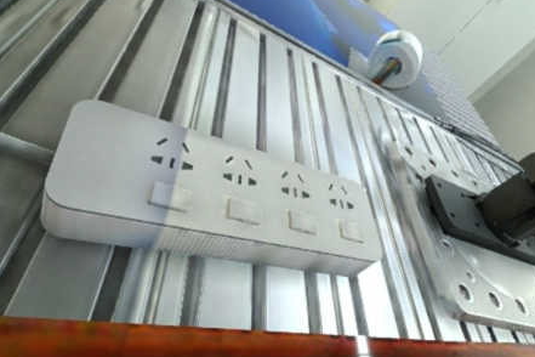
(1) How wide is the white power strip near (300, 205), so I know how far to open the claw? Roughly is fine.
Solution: 8 cm
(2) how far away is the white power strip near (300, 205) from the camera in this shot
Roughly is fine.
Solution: 23 cm
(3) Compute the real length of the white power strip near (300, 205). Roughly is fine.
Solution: 21 cm
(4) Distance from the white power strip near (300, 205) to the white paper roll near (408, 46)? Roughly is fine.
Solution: 59 cm
